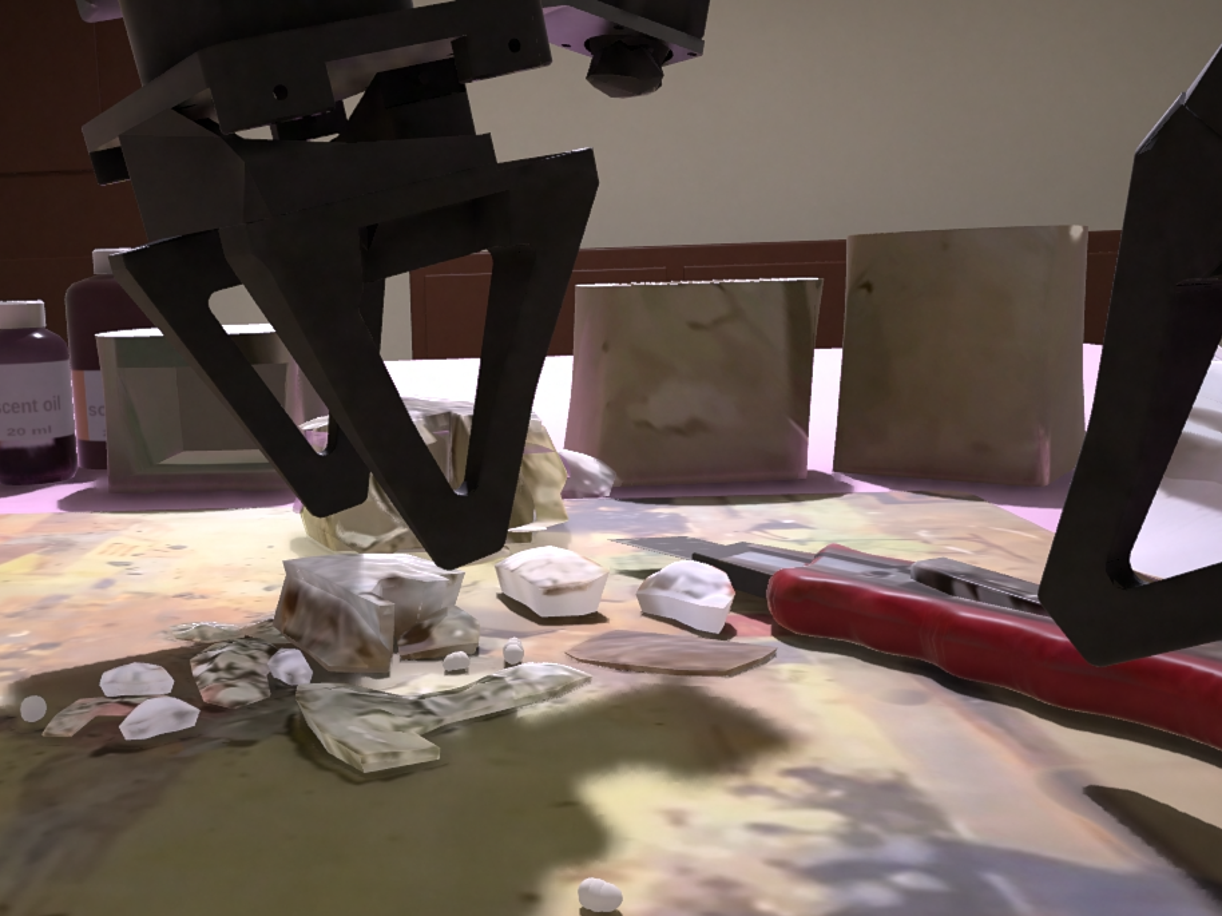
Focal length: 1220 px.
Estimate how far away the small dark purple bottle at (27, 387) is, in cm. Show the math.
Physical size ~ 6.4 cm
Edge pixels: (22, 327), (35, 483)
Apparent size = sqrt((35 - 22)**2 + (483 - 327)**2) = 157 px
Distance from the camera = focal length * physical size / apparent size = 1220 * 6.4 / 157 = 49.7 cm
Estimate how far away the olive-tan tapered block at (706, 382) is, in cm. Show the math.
Physical size ~ 9.3 cm
Edge pixels: (570, 386), (812, 379)
Apparent size = sqrt((812 - 570)**2 + (386 - 379)**2) = 242 px
Distance from the camera = focal length * physical size / apparent size = 1220 * 9.3 / 242 = 46.9 cm
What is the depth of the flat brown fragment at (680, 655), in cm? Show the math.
Physical size ~ 3.7 cm
Edge pixels: (577, 644), (756, 663)
Apparent size = sqrt((756 - 577)**2 + (663 - 644)**2) = 180 px
Distance from the camera = focal length * physical size / apparent size = 1220 * 3.7 / 180 = 25.1 cm
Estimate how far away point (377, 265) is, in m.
0.212
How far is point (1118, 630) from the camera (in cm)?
18.0
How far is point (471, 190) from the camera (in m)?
0.207
